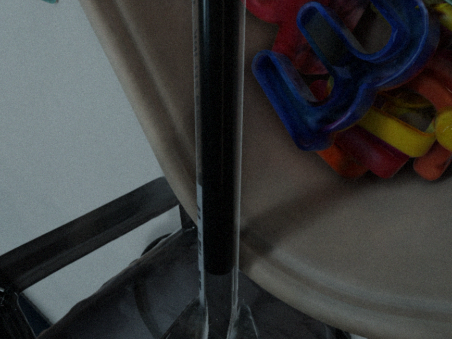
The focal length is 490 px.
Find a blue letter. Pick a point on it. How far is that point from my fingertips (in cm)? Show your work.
Where the fingertips would meet: at (219, 319), depth ≈ 10.5 cm
Blue letter: at (331, 33), depth ≈ 9.2 cm
Ahead = object depth - fingertip depth = 9.2 - 10.5 = -1.3 cm
Right of the fingertips ≈ 2.1 cm
Down from the fingertips ≈ -5.9 cm
Straight-line distance = √(ahead² + right² + down²) = √((-1.3)² + 2.1² + (-5.9)²) = 6.4 cm
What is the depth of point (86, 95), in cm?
20.5
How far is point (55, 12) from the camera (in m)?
0.19
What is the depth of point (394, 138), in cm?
9.6
